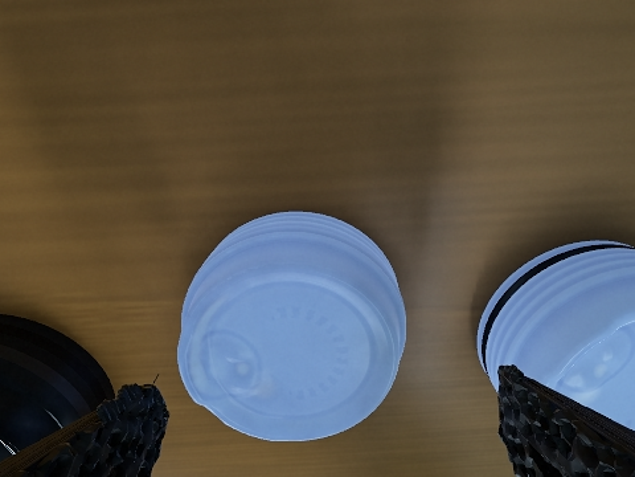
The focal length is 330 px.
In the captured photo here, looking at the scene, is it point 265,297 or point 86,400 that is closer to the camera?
point 265,297

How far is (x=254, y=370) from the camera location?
0.376 feet

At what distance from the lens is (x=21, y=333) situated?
14.1 centimetres

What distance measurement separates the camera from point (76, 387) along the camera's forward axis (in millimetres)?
141

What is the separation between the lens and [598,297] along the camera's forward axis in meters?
0.10

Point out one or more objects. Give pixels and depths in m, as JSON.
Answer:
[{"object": "white lid", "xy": [491, 338], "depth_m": 0.128}, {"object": "black lid", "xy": [31, 363], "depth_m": 0.134}]

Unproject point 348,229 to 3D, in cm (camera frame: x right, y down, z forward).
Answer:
(1.2, -0.3, 12.1)

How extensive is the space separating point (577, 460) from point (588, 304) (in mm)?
61

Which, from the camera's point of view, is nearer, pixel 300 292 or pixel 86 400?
pixel 300 292

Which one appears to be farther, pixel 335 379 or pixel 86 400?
pixel 86 400

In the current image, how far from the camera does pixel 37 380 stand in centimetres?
13.1

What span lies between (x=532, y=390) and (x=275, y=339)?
0.07 meters

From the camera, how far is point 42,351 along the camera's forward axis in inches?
5.47

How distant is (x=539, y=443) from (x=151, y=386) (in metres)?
0.09

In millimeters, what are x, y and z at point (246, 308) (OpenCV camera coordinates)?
(-22, 22, 107)

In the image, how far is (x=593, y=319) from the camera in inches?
3.78

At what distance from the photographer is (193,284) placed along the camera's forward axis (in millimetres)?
115

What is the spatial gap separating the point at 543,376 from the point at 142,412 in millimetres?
117
